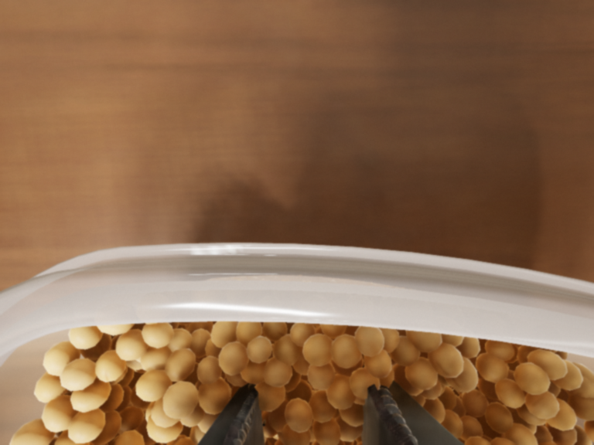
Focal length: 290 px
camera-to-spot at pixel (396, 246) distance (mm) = 118
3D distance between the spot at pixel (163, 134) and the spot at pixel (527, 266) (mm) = 155
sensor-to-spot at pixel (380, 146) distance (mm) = 116
